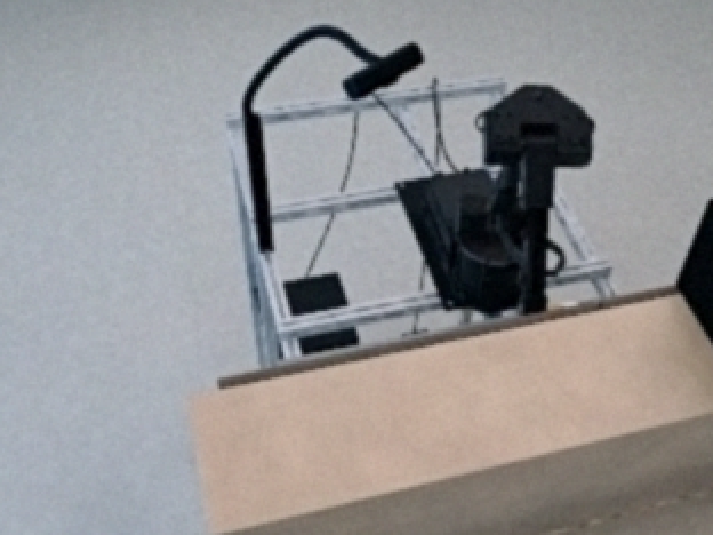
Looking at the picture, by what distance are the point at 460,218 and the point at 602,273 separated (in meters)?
0.27

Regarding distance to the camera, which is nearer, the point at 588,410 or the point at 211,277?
the point at 588,410

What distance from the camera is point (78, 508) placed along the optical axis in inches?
71.47

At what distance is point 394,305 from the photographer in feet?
3.96

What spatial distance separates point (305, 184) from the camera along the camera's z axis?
2.43 meters

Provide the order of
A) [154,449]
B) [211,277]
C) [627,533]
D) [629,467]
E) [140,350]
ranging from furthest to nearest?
[211,277] → [140,350] → [154,449] → [627,533] → [629,467]

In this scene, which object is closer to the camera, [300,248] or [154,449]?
[154,449]

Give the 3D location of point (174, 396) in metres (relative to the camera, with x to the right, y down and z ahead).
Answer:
(-0.379, 0.272, 1.986)

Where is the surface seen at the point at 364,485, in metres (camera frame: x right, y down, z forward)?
(0.005, 0.143, 0.605)

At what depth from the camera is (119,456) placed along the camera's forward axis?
74.46 inches

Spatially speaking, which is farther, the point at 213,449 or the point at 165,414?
the point at 165,414

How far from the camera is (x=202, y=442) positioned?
2.062ft

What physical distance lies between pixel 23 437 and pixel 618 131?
1718mm

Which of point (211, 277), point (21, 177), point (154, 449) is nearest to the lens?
point (154, 449)

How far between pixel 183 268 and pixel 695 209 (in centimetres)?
131.6

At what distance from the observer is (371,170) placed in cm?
246.4

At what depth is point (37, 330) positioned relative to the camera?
210.5 centimetres

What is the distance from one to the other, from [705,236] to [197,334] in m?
1.56

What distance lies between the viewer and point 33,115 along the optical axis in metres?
2.60

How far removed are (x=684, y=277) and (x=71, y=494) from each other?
1.45 meters

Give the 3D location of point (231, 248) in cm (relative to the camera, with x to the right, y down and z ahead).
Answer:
(-29.8, -4.6, 227.3)

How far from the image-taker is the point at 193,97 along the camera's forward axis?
266.1cm

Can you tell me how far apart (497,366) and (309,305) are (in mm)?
1046
